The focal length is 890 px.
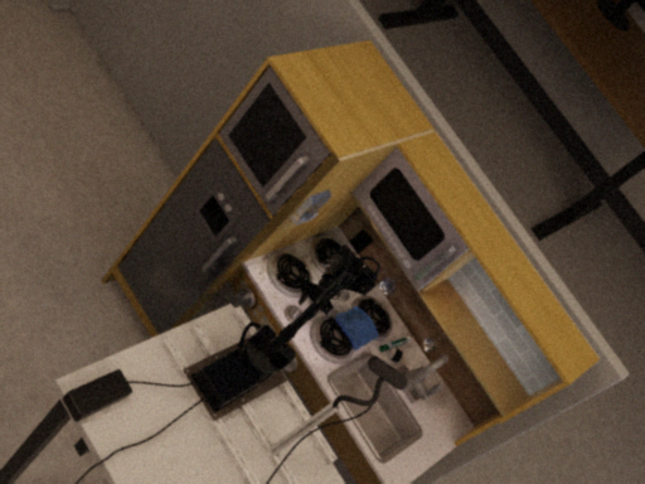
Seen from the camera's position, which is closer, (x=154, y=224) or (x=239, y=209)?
(x=239, y=209)

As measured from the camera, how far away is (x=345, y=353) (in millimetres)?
2271

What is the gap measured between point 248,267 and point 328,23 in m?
0.740

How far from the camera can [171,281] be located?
8.193ft

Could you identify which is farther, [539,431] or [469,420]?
[539,431]

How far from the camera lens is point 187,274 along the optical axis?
2442mm

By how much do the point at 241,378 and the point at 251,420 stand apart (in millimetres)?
97

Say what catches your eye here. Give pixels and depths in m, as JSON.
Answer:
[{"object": "gray door", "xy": [159, 259], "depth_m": 2.508}, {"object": "blue cloth", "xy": [354, 320], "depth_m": 2.350}, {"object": "microwave door", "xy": [430, 233], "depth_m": 2.152}, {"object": "grey door", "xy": [289, 156], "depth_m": 2.067}]

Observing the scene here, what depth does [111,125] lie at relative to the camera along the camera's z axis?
10.170 feet

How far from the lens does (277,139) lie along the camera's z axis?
2076mm

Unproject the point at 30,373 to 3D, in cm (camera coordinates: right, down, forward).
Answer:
(-80.8, 36.5, 245.3)

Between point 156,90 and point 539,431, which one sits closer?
point 156,90

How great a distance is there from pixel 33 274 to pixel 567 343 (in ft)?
5.047

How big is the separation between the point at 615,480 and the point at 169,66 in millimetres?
2370

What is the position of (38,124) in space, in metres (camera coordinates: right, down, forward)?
(-0.939, -0.389, 2.927)

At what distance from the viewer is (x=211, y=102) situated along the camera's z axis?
2884 millimetres

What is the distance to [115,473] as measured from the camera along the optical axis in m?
1.733

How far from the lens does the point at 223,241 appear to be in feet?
7.556
